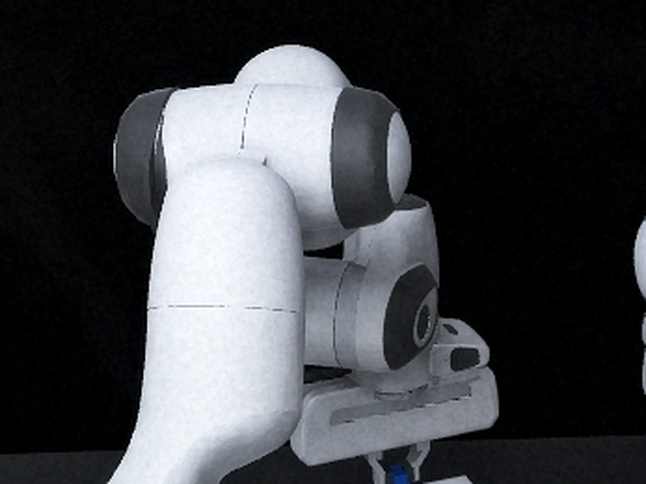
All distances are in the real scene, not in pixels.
Report the point-to-point distance between point (486, 417) and point (323, 146). Answer: 2.1 ft
What's the distance to point (486, 417) from the camera position? Answer: 7.6 ft
Next, the distance between point (345, 168) and point (261, 149). Answer: 0.2 ft
Which is closest to the camera between point (471, 378) and point (261, 149)? Answer: point (261, 149)
depth of point (213, 337) Answer: 5.4 ft
Give me the depth of point (345, 168). Answer: 5.7 ft
What distance is point (332, 367) from the camera at? Answer: 7.4 ft
what is distance of point (323, 146) to the camera Answer: 5.7 ft
